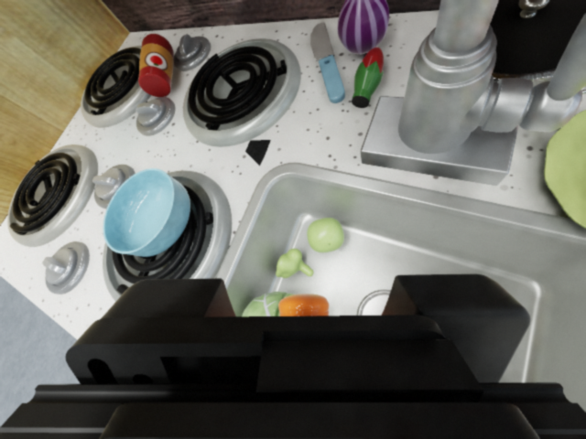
1. Camera-to-light blue bowl at (x=151, y=198) range? Answer in mm. Use a full sentence.
The distance between the lens and the light blue bowl at (x=151, y=198) is 230 mm.
2. Camera-to-dial at (x=58, y=270) range? Answer in mm. Use a full sentence.
The distance between the lens and the dial at (x=58, y=270) is 245 mm.
3. Camera-to-faucet lever at (x=550, y=108) range? Answer in mm. Use a full sentence.
The distance between the lens and the faucet lever at (x=550, y=108) is 124 mm.
4. Camera-to-knife at (x=334, y=91) range? Answer in mm. Use a full sentence.
The distance between the lens and the knife at (x=334, y=91) is 226 mm.
5. Camera-to-point at (x=450, y=81) range? Answer in mm. Use a full sentence.
The distance between the lens and the point at (x=450, y=81) is 123 mm.
6. Camera-to-point at (x=158, y=321) range? Answer in mm. Use a full sentence.
The distance between the lens and the point at (x=158, y=321) is 42 mm.
7. how far away is the point at (x=263, y=198) from the camera in this shot
Answer in mm. Use a full sentence.
The camera's distance to the point at (x=263, y=198) comes out to 215 mm.
8. Give me the range from the camera to the point at (x=485, y=25). Answer in mm. Use a full sentence.
The camera is separated from the point at (x=485, y=25) by 105 mm.
